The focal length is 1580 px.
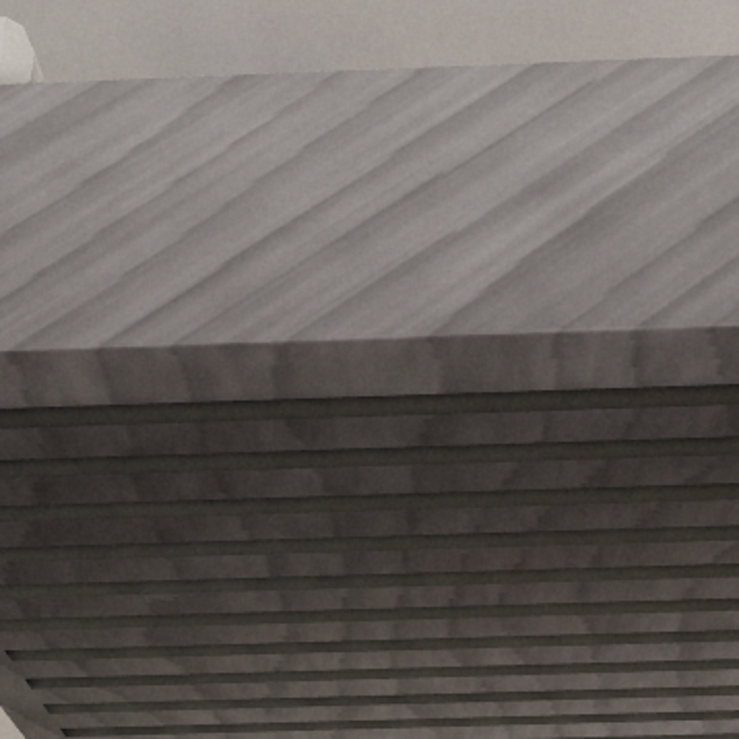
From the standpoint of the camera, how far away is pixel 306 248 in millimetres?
90

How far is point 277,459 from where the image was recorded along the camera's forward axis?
0.098 meters

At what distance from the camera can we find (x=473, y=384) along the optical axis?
0.091 metres

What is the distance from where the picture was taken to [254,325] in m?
0.088

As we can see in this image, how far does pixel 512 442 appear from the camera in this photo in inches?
3.80

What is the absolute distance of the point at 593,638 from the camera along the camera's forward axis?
124mm

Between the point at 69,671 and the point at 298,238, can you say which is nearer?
the point at 298,238

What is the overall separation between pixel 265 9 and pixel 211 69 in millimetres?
17

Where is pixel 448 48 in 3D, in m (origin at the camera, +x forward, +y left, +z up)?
(0.232, -0.012, 0.047)

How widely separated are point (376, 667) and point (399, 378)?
0.149 feet

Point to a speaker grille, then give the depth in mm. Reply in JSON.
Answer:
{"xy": [341, 337], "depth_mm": 87}

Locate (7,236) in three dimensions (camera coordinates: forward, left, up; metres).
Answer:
(0.092, 0.021, 0.008)

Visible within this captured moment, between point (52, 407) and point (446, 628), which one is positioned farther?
point (446, 628)

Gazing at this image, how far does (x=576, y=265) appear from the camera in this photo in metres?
0.088

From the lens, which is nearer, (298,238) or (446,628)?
(298,238)

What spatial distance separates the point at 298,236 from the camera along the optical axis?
9.1 cm

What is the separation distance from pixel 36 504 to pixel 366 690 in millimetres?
41

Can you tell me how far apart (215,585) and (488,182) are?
4.0 centimetres
